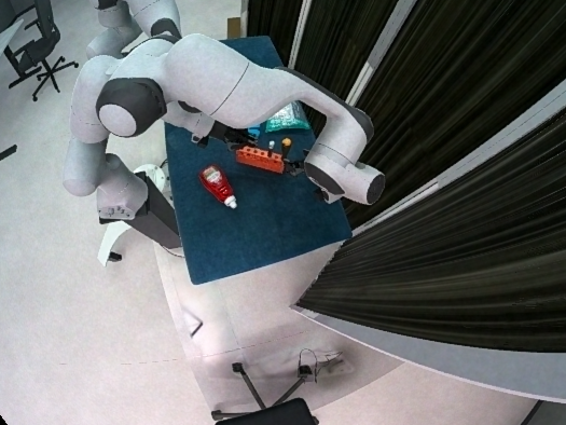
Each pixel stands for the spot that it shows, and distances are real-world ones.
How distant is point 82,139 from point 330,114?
1.712 feet

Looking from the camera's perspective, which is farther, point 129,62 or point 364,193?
point 364,193

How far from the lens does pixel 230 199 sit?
845mm

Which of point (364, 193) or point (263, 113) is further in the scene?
point (364, 193)

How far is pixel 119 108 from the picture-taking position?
0.279m

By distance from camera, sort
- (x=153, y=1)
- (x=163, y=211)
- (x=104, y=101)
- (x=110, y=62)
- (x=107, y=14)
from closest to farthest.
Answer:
(x=104, y=101) < (x=110, y=62) < (x=153, y=1) < (x=107, y=14) < (x=163, y=211)

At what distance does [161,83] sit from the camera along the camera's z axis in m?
0.303

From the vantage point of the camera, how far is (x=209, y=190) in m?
0.861

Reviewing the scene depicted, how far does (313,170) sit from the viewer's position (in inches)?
19.17

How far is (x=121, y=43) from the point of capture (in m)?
0.638

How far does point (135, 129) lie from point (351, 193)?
42.0 centimetres

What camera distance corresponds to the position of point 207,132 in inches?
27.10

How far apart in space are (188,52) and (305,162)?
0.307 metres

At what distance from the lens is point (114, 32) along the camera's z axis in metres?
0.594

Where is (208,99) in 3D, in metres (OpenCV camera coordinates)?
(-0.108, -0.158, 0.327)

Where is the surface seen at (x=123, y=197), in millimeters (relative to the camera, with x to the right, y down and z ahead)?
(-522, -42, 717)

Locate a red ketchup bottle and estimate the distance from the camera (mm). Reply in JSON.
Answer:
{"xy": [218, 179], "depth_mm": 853}

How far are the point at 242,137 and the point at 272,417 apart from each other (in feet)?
3.725

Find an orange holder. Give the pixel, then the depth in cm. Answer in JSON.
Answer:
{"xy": [248, 151], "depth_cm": 89.2}
